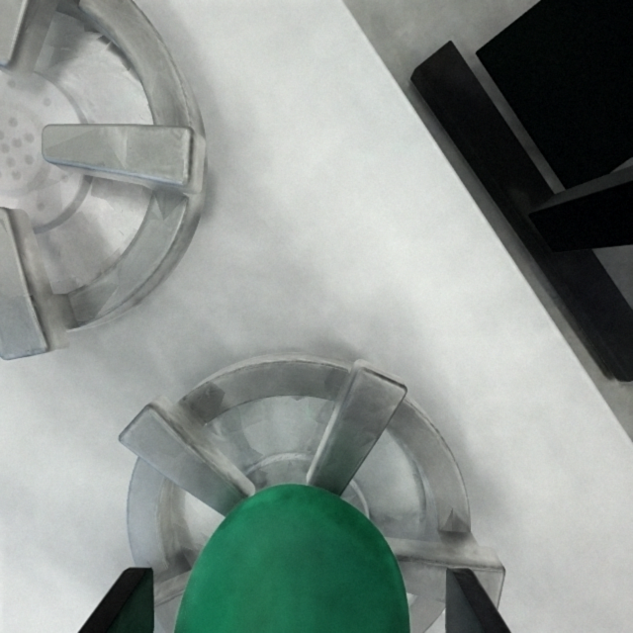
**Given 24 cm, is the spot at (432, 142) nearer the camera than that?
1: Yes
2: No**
1: Yes

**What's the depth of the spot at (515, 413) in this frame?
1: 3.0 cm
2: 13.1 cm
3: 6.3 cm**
2: 13.1 cm

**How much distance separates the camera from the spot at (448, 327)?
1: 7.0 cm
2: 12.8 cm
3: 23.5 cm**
2: 12.8 cm

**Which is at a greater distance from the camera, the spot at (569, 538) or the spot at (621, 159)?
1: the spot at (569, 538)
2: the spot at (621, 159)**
2: the spot at (621, 159)

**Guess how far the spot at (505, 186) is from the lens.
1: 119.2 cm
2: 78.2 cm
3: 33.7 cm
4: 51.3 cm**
4: 51.3 cm

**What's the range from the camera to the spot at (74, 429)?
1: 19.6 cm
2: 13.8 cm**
2: 13.8 cm

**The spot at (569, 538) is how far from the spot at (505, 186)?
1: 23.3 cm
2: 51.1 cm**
2: 51.1 cm

